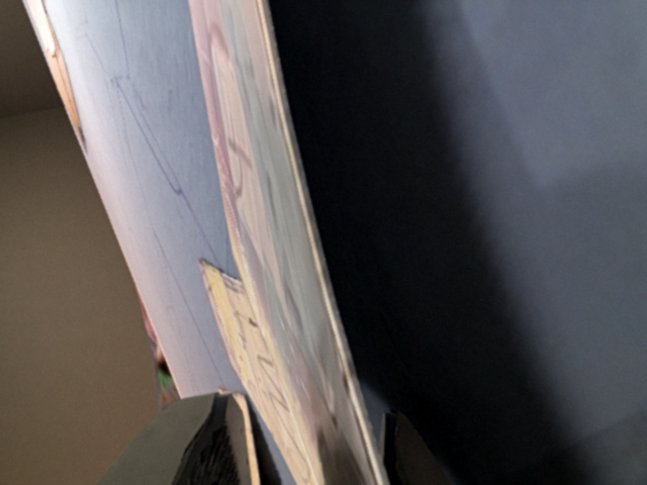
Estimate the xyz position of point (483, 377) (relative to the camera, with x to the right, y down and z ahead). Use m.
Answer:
(0.029, 0.025, 0.089)

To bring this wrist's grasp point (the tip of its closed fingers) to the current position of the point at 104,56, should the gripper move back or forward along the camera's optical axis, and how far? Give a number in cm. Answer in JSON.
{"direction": "forward", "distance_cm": 27.9}

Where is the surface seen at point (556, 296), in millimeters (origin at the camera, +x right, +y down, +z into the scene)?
(33, 8, 68)

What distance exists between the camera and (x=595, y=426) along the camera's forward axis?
0.228 ft

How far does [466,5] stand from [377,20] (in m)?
0.021

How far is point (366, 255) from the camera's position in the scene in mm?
113

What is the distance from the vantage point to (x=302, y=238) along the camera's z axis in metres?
0.079

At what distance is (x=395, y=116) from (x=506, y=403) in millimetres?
54

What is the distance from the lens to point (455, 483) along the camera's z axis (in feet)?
0.364

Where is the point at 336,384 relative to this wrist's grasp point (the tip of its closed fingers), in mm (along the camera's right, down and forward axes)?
(4, -15, -32)

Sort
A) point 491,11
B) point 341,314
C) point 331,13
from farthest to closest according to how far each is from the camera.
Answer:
point 341,314
point 331,13
point 491,11

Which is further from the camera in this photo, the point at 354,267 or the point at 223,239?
the point at 223,239

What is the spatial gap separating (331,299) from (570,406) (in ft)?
0.128

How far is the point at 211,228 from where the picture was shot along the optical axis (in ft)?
0.815

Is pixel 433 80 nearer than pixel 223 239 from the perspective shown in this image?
Yes

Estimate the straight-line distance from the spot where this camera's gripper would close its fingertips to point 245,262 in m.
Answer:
0.074

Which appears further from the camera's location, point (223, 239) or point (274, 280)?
point (223, 239)

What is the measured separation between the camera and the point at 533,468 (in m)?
0.085

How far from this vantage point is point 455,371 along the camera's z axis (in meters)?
0.096

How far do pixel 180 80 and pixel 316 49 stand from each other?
12.5cm

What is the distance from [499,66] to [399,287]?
0.172 ft

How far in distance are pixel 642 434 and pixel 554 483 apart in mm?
24

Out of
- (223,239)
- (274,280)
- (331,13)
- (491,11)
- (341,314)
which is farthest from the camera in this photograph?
(223,239)

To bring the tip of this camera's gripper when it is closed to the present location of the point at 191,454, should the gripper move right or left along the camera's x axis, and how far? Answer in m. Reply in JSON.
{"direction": "left", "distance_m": 0.017}

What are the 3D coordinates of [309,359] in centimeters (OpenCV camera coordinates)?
(-0.3, 2.3, 9.6)

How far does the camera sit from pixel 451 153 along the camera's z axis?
0.078 m

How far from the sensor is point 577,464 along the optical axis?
0.075 m
